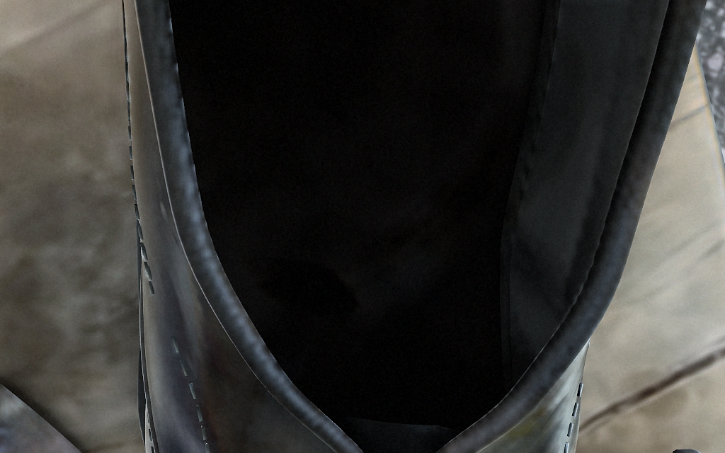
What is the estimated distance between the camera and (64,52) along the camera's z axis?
15.9 cm

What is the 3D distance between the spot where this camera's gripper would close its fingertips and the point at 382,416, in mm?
76

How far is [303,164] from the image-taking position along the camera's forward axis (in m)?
0.151

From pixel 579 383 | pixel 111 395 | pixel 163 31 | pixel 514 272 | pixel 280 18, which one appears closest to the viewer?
pixel 163 31

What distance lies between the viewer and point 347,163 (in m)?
0.151

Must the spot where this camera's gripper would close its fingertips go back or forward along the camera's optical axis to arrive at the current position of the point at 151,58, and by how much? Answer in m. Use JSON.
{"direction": "back", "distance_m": 0.022}

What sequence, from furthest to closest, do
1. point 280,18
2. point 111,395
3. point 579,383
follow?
point 111,395
point 280,18
point 579,383

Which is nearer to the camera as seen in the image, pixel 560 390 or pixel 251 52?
pixel 560 390

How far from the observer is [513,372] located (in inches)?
6.82

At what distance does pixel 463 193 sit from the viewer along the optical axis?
0.154 metres

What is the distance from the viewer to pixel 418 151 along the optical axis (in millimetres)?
149

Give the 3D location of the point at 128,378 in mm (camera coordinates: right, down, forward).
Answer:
(-61, 39, 194)

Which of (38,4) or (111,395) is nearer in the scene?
(38,4)

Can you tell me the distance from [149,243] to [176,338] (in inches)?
0.57

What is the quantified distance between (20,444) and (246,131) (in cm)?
10.1

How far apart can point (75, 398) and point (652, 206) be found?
0.153 meters

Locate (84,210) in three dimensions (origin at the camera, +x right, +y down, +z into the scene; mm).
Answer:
(-64, -4, 174)

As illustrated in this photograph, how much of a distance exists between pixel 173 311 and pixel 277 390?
2.1 cm

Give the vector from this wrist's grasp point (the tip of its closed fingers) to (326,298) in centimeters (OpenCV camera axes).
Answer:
(-0.8, -2.2, 5.8)

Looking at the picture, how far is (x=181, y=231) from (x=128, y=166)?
0.084m

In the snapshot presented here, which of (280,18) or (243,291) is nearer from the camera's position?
(280,18)

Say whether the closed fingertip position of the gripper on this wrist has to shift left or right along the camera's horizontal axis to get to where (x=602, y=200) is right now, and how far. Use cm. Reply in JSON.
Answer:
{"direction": "right", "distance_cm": 3.7}

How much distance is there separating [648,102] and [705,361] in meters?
0.128

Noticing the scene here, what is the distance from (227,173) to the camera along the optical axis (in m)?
0.152

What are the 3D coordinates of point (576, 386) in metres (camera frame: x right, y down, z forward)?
(0.032, 0.024, 0.112)

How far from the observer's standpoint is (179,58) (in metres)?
0.140

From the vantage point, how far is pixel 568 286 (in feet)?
0.421
